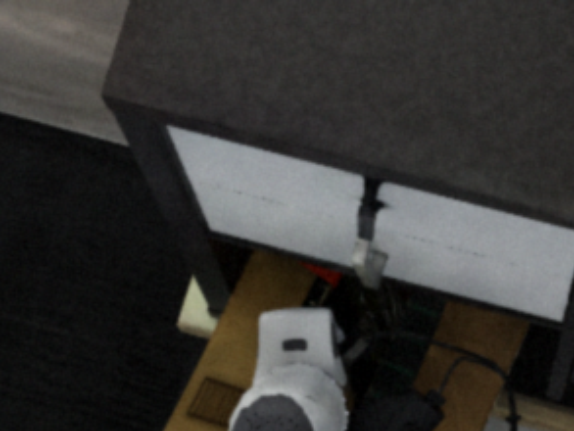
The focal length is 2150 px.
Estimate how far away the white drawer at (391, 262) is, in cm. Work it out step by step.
Actual size ≈ 32.7 cm
Opposite edges: (204, 214), (565, 308)
Size in the image = sqrt((565 - 204)^2 + (308 - 214)^2) = 373 px
Distance from the camera = focal length * actual size / size in the image = 2150 * 32.7 / 373 = 188.5 cm
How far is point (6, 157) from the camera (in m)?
3.29
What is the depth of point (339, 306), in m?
2.29
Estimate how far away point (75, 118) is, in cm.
329.9
